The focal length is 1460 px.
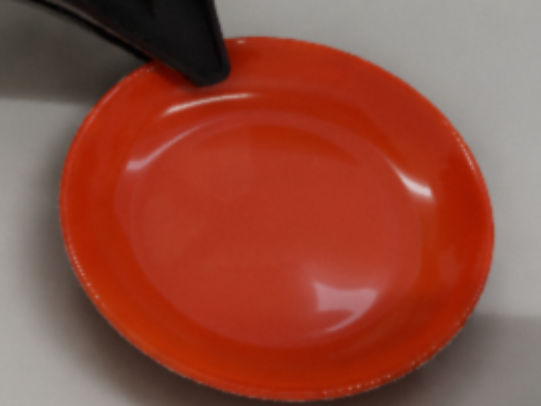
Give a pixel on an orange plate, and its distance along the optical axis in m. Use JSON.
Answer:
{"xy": [317, 215], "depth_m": 0.529}

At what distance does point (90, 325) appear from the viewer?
506mm

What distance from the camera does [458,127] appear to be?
1.890 feet

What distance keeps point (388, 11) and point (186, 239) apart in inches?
6.00

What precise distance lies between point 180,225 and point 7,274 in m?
0.06

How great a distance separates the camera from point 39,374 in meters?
0.49

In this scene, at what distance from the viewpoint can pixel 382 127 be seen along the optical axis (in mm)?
553

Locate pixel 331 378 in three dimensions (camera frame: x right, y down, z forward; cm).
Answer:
(2.0, 5.8, 48.3)

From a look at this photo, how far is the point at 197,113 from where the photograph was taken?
0.55m

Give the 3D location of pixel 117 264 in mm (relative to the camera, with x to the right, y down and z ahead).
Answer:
(-52, 21, 504)

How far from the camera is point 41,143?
21.53 inches

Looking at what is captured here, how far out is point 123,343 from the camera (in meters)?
0.50

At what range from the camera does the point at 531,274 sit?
54.0cm
